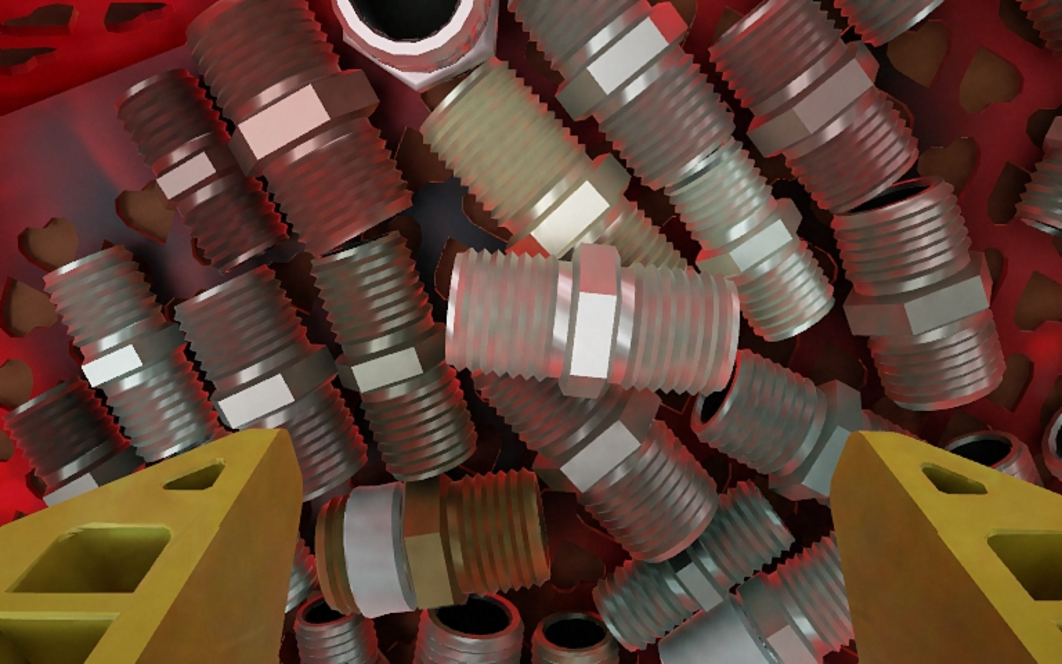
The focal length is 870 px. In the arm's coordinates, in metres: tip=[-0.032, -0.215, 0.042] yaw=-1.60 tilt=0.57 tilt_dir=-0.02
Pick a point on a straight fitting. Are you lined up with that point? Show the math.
Straight fitting: at (268, 347)
Where the gripper would land: (556, 375)
Gap right in the image ≈ -0.049 m
Gap up in the image ≈ 0.004 m
Image right, in the arm's axes = (cos(yaw), sin(yaw)) = (cos(-1.60), sin(-1.60)) = (-0.029, -1.000)
Image up, in the arm's axes = (-sin(yaw), cos(yaw)) = (1.000, -0.029)
Move = gap right × image right + gap up × image up = -0.049 × (-0.029, -1.000) + 0.004 × (1.000, -0.029) = (0.005, 0.049) m
Target = tip + move = (-0.032, -0.215) + (0.005, 0.049) = (-0.027, -0.166) m
Length of the move = √(0.005² + 0.049²) = 0.049 m
Lined up (within 0.02 m)? 0.049 ≥ 0.02, so no
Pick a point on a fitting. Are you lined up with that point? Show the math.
Fitting: at (728, 555)
Where the gripper would land: (556, 375)
Gap right in the image ≈ 0.032 m
Gap up in the image ≈ -0.035 m
Image right, in the arm's axes = (cos(yaw), sin(yaw)) = (cos(-1.60), sin(-1.60)) = (-0.029, -1.000)
Image up, in the arm's axes = (-sin(yaw), cos(yaw)) = (1.000, -0.029)
Move = gap right × image right + gap up × image up = 0.032 × (-0.029, -1.000) + (-0.035) × (1.000, -0.029) = (-0.036, -0.031) m
Target = tip + move = (-0.032, -0.215) + (-0.036, -0.031) = (-0.068, -0.246) m
Length of the move = √((-0.036)² + (-0.031)²) = 0.048 m
Lined up (within 0.02 m)? 0.048 ≥ 0.02, so no
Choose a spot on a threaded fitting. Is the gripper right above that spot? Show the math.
Threaded fitting: at (405, 529)
Where the gripper would land: (556, 375)
Gap right in the image ≈ -0.026 m
Gap up in the image ≈ -0.028 m
Image right, in the arm's axes = (cos(yaw), sin(yaw)) = (cos(-1.60), sin(-1.60)) = (-0.029, -1.000)
Image up, in the arm's axes = (-sin(yaw), cos(yaw)) = (1.000, -0.029)
Move = gap right × image right + gap up × image up = -0.026 × (-0.029, -1.000) + (-0.028) × (1.000, -0.029) = (-0.027, 0.027) m
Target = tip + move = (-0.032, -0.215) + (-0.027, 0.027) = (-0.059, -0.188) m
Length of the move = √((-0.027)² + 0.027²) = 0.038 m
Lined up (within 0.02 m)? 0.038 ≥ 0.02, so no
